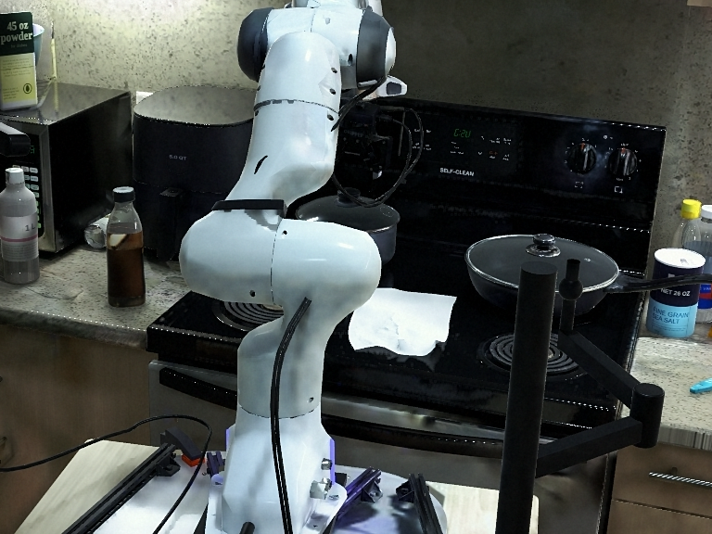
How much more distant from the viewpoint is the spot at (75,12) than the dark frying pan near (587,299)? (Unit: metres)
0.57 metres

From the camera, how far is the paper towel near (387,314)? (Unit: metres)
2.00 metres

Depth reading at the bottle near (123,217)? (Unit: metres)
2.09 metres

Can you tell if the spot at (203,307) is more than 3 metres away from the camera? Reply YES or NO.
NO

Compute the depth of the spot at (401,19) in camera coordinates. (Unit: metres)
2.34 metres

